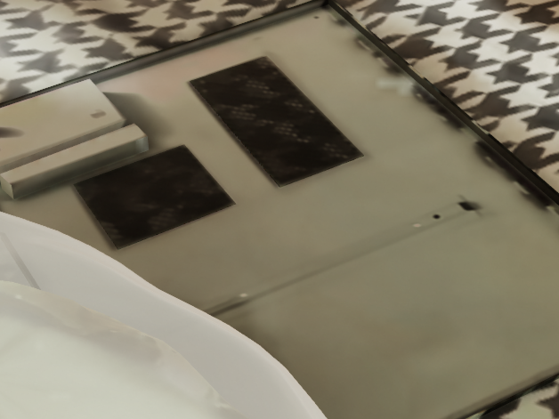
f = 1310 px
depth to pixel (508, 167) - 89 centimetres.
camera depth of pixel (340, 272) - 82 centimetres.
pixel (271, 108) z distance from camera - 94 centimetres.
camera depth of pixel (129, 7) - 104 centimetres.
